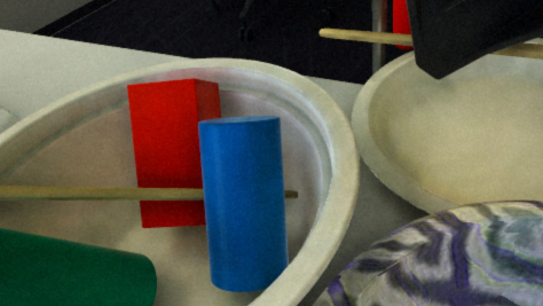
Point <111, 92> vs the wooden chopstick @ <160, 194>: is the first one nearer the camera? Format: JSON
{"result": false}
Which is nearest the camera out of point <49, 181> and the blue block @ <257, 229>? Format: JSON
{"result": "blue block @ <257, 229>"}
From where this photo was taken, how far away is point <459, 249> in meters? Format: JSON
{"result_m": 0.138}
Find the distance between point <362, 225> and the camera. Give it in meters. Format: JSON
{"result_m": 0.193}
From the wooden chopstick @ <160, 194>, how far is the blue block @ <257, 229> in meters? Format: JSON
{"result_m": 0.045}
